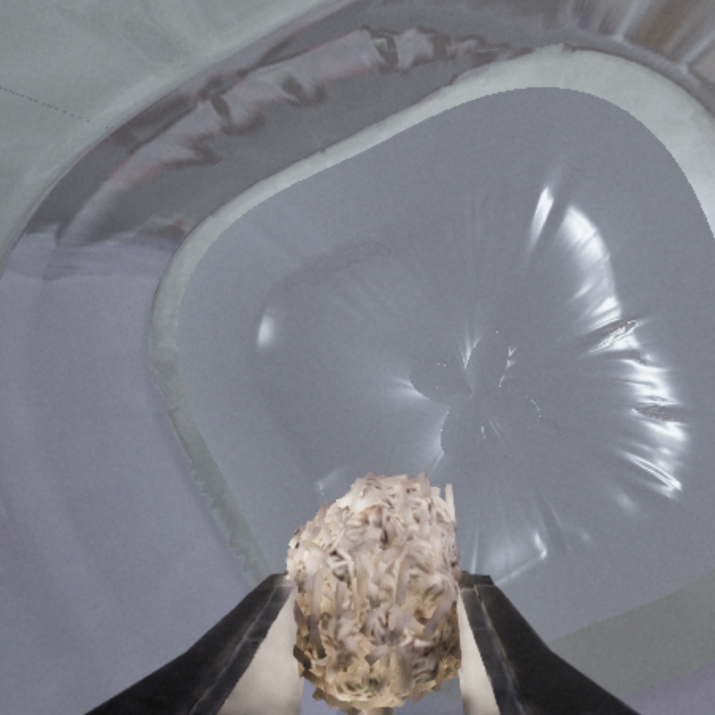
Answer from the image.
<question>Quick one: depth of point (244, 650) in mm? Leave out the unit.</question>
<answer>104</answer>
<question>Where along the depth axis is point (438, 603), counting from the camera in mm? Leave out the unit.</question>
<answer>130</answer>
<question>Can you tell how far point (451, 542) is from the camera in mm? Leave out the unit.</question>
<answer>137</answer>
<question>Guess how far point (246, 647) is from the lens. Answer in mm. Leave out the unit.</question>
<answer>105</answer>
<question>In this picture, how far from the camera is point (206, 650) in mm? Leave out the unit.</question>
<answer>104</answer>
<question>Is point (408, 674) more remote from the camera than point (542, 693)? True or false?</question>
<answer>True.</answer>
